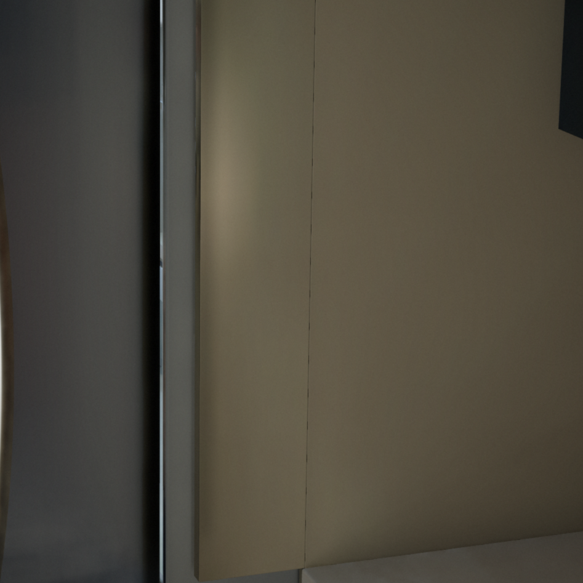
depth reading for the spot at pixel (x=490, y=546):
2.5 m.
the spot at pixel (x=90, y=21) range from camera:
2.1 m.
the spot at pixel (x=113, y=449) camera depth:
2.3 m.
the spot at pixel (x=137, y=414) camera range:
2.3 m.
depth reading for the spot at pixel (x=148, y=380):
2.3 m.
